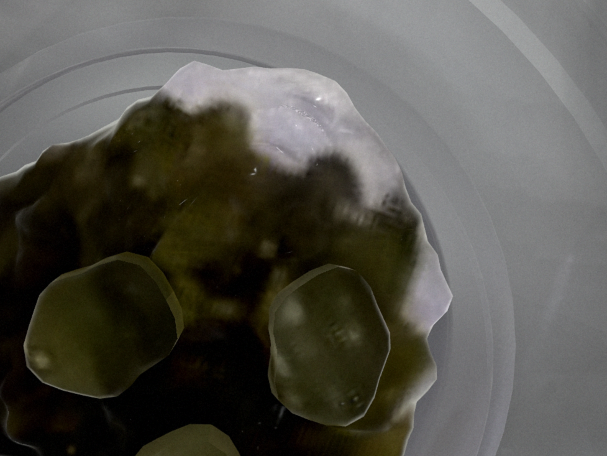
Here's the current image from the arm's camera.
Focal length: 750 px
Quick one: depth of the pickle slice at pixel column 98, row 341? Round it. About 0.13 m
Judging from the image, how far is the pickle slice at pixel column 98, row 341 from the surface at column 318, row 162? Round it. About 0.05 m
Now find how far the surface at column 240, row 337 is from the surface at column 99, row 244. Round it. About 0.03 m
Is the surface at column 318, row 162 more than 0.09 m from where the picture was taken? Yes
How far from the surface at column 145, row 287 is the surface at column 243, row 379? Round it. About 0.03 m
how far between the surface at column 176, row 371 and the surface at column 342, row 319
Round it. About 0.03 m
